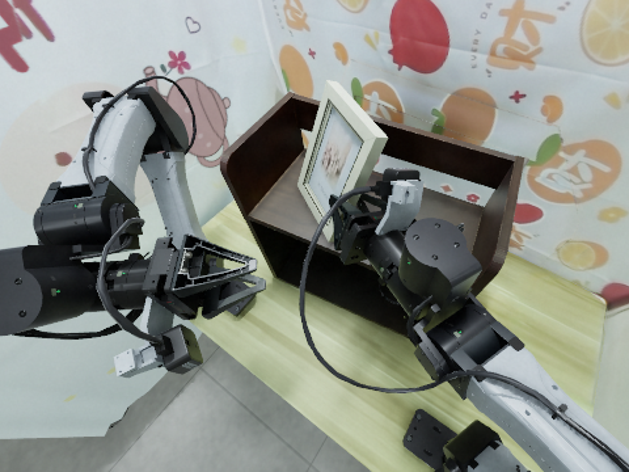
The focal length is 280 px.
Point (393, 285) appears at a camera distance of 13 in.
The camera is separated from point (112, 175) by 15 in.
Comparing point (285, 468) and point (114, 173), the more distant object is point (285, 468).
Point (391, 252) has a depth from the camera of 13 in.
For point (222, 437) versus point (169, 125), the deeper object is point (222, 437).
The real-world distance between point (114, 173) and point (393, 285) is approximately 14 in.
